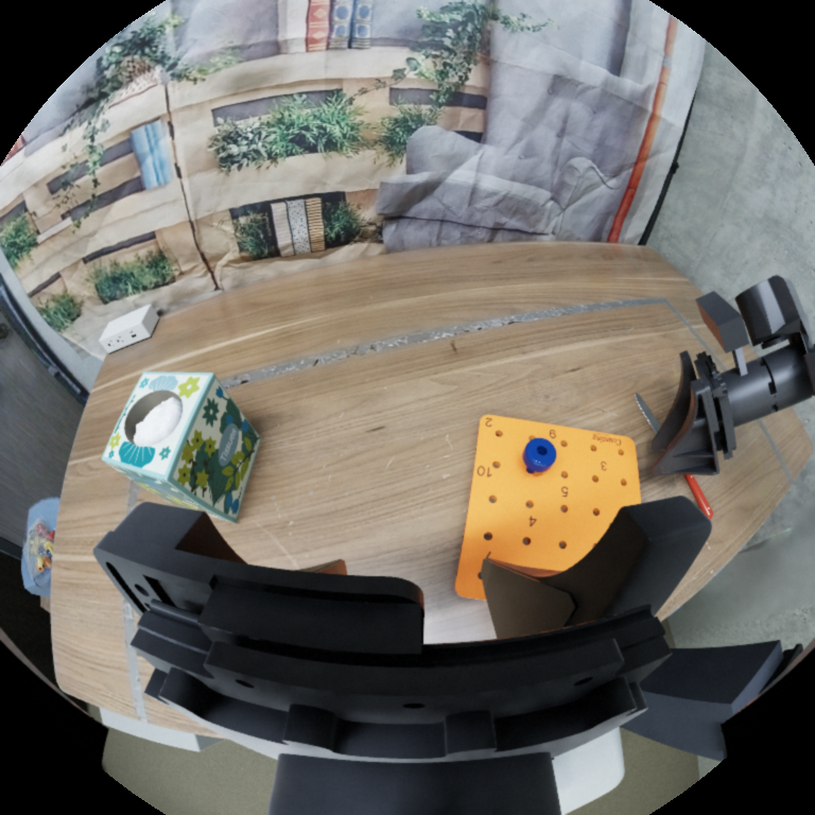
Question: Where's the tissue box @ (171, 435) relative to the claw, left or right? Answer in JSON.
Answer: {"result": "left"}

Question: The blue peg toy @ (538, 452) within 500 millimetres of the fingers' ends? Answer in JSON.
Answer: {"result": true}

Question: Which side of the fingers is the spot at pixel (370, 349) on, and how far over, in mm? Answer in JSON. Count left as positive.
Answer: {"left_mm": 58}

Question: lateral offset of the spot at pixel (213, 451) from the gripper fingers, in mm? Answer in JSON. Positive means left.
Answer: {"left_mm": 191}

Question: fingertips to the tissue box @ (171, 435), forward component along the tool axis only, in mm? Answer in JSON.
Answer: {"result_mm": 96}

Question: For the hand to aim right at the tissue box @ (171, 435), up or down according to its camera? Answer in JSON.
Answer: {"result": "up"}

Question: Left of the end effector or right of it, where's the spot at pixel (257, 474)? Answer in JSON.
Answer: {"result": "left"}

